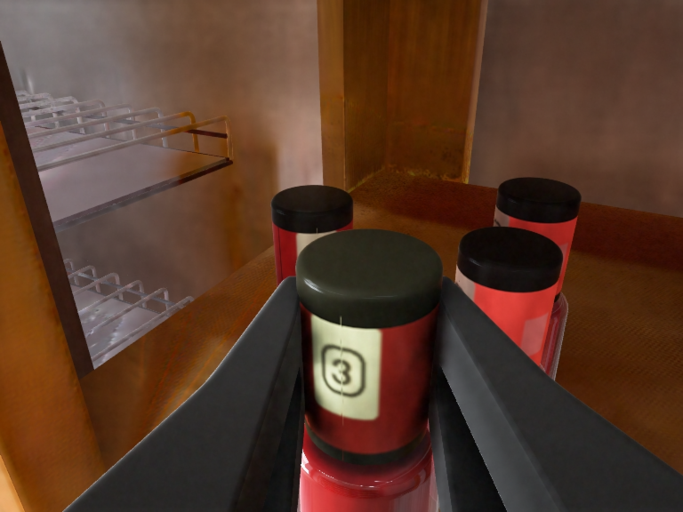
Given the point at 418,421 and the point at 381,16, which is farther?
the point at 381,16

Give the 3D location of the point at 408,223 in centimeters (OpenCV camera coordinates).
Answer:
(3.8, -1.9, 30.8)

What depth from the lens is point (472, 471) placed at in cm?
7.7

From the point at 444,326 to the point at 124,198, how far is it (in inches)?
10.03

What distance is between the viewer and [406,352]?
0.251 feet

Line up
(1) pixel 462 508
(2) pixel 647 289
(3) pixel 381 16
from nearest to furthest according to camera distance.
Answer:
(1) pixel 462 508, (2) pixel 647 289, (3) pixel 381 16

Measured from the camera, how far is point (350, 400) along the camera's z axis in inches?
3.13

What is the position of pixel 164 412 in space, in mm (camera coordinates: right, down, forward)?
(-58, 51, 176)

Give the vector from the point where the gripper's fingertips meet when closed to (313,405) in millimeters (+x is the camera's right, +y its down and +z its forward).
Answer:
(-9, 16, -8)

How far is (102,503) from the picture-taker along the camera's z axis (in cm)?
4.1

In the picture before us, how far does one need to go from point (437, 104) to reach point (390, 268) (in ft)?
1.063

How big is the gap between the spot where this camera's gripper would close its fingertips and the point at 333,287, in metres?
0.022

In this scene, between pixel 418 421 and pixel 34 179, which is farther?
pixel 34 179

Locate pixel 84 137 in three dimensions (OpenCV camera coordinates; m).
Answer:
(-0.140, -0.065, 0.292)

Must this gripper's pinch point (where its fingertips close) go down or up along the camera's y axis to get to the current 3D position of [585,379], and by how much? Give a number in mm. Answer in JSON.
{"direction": "down", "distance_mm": 35}

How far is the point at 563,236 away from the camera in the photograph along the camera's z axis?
0.144 meters

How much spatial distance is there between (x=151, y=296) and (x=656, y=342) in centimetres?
36.2

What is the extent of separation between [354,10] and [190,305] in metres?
0.197

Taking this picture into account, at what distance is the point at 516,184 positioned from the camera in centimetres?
15.2

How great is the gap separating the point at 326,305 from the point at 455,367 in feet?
0.062

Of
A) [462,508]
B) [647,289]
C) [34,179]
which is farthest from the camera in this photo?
[647,289]

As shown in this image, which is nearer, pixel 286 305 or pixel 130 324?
pixel 286 305

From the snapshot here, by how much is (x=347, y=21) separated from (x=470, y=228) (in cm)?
13.8

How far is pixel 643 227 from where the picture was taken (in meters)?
0.302

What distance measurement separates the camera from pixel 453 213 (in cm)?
32.0

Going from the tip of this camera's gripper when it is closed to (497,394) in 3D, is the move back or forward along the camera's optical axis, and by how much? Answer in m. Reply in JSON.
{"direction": "back", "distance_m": 0.039}

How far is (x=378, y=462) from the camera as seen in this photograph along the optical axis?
0.280ft
